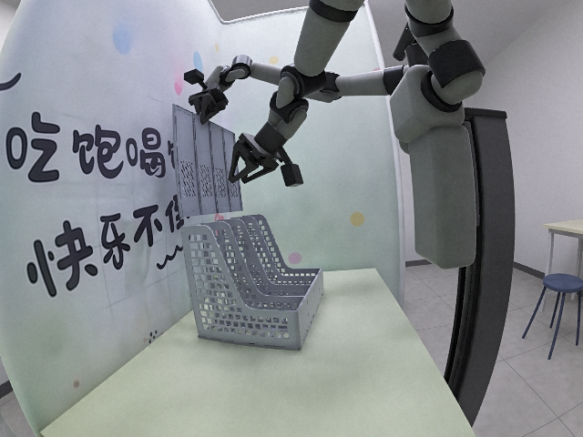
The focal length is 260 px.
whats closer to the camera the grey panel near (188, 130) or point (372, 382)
Point (372, 382)
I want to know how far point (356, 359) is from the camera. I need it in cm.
About 42.9cm
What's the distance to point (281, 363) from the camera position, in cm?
About 44.0cm
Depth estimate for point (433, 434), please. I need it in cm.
About 21.4cm
